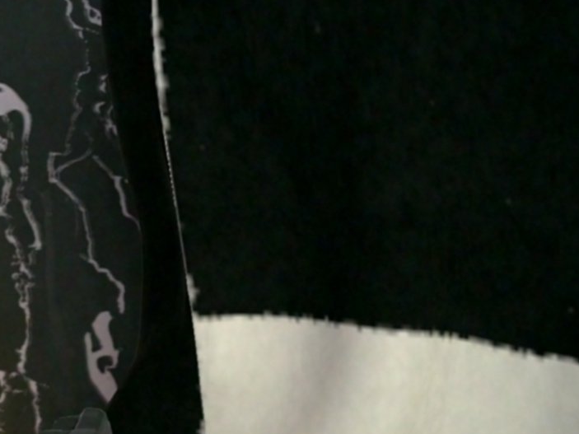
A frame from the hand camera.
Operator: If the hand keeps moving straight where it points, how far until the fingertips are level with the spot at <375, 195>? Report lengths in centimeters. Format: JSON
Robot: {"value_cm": 7.6}
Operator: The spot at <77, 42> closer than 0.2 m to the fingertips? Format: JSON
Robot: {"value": false}
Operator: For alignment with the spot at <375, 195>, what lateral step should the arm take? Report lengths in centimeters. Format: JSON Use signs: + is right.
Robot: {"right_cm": 2.7}
